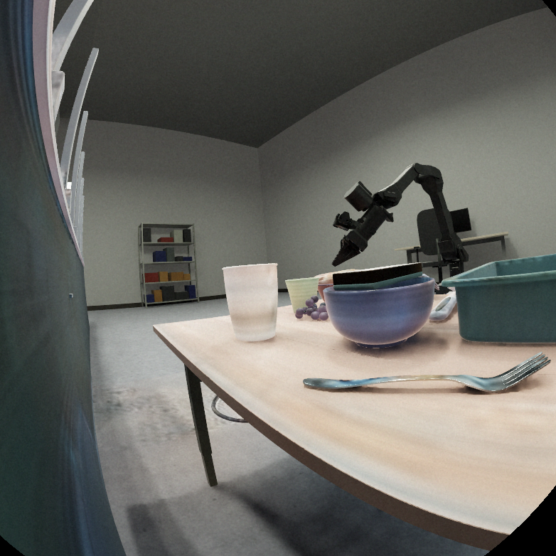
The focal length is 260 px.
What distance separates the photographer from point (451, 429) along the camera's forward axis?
0.111 metres

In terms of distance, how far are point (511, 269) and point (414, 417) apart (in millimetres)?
467

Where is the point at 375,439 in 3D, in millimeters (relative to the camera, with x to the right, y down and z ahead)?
(56, 91, 122)

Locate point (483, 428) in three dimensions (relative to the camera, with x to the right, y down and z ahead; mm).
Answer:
(116, 87, 99)

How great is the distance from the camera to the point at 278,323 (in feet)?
1.665

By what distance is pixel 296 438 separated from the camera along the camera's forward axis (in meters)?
0.136

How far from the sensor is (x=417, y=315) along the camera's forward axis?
249 mm

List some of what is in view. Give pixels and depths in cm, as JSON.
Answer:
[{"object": "green tray", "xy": [544, 307], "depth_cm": 15.4}, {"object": "white cup", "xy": [252, 293], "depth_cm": 36.3}]

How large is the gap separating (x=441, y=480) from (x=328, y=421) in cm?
8.4

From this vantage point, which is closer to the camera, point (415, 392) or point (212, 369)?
point (415, 392)

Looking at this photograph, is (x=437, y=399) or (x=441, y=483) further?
(x=437, y=399)

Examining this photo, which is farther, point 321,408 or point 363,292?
point 363,292

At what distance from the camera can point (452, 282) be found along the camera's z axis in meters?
0.229

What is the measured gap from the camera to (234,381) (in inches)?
9.06

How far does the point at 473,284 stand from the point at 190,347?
1.175 feet

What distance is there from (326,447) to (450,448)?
0.220 ft

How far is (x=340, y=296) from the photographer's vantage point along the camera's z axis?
0.901ft

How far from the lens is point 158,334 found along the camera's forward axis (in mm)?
477
